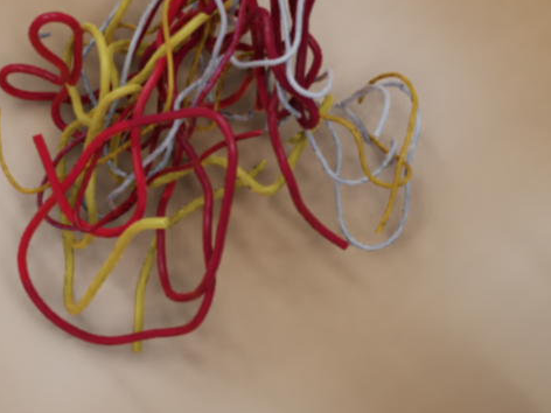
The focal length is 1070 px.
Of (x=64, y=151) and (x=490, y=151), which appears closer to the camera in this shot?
(x=64, y=151)

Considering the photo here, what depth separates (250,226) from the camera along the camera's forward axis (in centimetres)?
36.8

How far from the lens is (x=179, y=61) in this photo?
33.6 centimetres

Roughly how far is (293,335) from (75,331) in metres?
0.071

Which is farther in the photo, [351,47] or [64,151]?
[351,47]

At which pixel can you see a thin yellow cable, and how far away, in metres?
[388, 210], 0.338 metres

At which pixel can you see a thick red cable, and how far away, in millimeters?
(208, 288), 327 millimeters

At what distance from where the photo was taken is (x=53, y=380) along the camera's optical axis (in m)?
0.351

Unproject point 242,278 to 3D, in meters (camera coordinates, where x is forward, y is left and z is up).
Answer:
(0.363, 0.011, -0.024)

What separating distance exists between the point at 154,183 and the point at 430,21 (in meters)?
0.119

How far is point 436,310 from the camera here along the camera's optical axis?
36.3cm

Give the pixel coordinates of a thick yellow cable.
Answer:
[96,116]

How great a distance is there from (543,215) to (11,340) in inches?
7.27

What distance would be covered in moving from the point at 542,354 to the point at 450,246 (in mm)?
46

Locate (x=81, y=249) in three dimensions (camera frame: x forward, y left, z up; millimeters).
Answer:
(363, 66, -14)

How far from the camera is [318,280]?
36.4 cm

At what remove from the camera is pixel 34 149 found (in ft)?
1.219

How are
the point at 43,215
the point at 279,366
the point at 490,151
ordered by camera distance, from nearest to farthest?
the point at 43,215
the point at 279,366
the point at 490,151

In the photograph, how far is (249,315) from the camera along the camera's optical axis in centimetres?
36.0

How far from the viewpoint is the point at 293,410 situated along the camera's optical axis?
1.155ft
